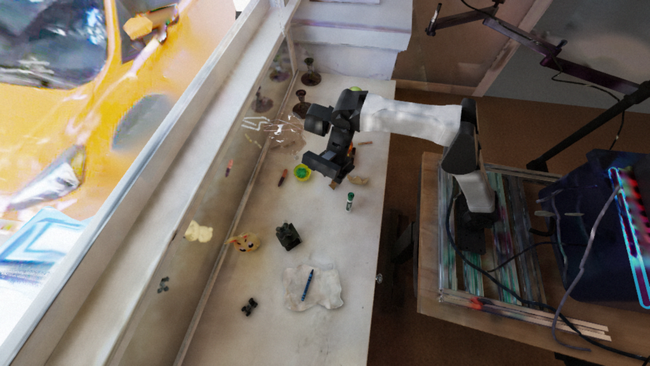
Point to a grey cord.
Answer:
[616,190]

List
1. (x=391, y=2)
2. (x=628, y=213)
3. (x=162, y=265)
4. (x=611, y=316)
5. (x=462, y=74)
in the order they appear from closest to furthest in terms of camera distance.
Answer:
(x=162, y=265), (x=628, y=213), (x=611, y=316), (x=391, y=2), (x=462, y=74)

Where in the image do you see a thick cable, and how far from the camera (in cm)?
(515, 294), 61.6 cm

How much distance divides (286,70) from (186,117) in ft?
1.770

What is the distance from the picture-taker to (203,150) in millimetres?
491

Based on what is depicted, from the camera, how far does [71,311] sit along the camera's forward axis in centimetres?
34.3

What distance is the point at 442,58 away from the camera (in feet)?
6.173

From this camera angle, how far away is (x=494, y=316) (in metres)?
0.639

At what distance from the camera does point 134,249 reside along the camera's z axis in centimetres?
39.5

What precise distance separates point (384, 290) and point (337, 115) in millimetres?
1270

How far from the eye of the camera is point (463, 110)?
0.411 metres

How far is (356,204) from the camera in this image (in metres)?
0.725

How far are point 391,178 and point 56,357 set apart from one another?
5.595 feet

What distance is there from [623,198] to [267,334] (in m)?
0.938

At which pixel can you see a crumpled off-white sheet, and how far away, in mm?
[328, 283], 588 mm

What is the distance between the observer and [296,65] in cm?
101.7

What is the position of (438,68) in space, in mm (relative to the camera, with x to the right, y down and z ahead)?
(1006, -1012, 1968)

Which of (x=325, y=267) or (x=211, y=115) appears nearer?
(x=211, y=115)

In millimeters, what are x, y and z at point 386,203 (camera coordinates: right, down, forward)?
(455, 148, 1645)

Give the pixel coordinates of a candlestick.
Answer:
[313,76]

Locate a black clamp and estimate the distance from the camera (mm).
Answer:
(292, 241), 608 mm

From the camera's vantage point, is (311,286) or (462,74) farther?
(462,74)

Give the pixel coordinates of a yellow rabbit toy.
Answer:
(250, 243)
